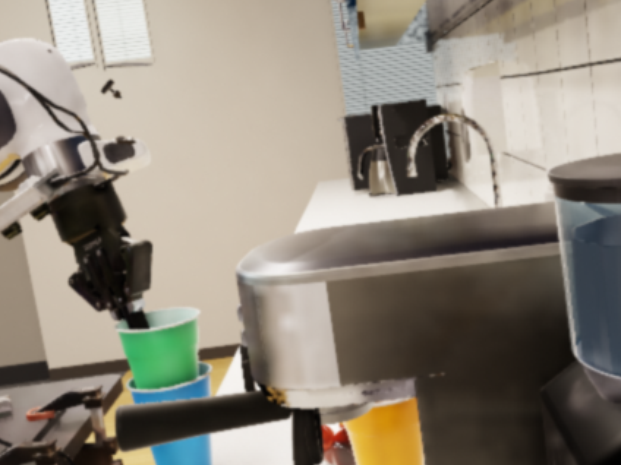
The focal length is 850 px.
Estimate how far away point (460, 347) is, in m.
0.502
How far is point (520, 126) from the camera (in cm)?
200.7
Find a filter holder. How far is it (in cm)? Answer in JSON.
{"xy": [236, 407], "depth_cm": 58.4}
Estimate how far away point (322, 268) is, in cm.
50.0
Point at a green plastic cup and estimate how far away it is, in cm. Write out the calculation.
Position in the image: (175, 361)
Edge pixels: (126, 355), (199, 341)
Span in pixels = sqrt((199 - 126)^2 + (355 - 341)^2) = 74 px
Actual span ≈ 7.7 cm
Depth = focal length * actual span / span in pixels = 850 * 7.7 / 74 = 88.4 cm
